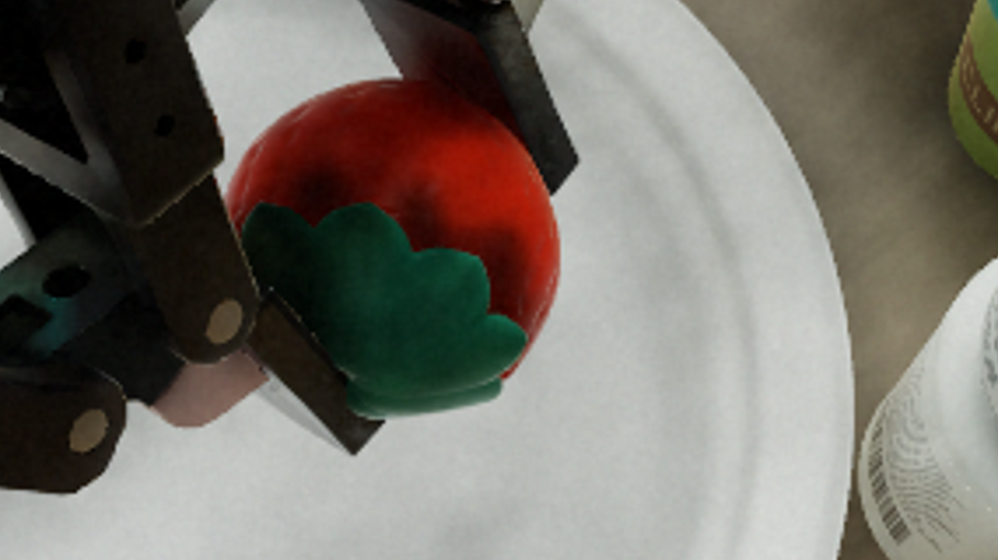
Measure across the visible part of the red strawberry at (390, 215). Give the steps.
True size ≈ 4.3 cm
Edge pixels: (305, 101), (510, 375)
Size in pixels = √((510 - 305)² + (375 - 101)²) = 342 px
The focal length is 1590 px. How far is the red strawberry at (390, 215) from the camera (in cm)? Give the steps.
Depth = focal length · true size / size in pixels = 1590 · 4.3 / 342 = 20.0 cm
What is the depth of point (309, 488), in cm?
27.9
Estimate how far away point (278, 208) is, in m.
0.191
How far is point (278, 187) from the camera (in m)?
0.193
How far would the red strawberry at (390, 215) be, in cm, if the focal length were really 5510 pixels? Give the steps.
Depth = focal length · true size / size in pixels = 5510 · 4.3 / 342 = 69.3 cm
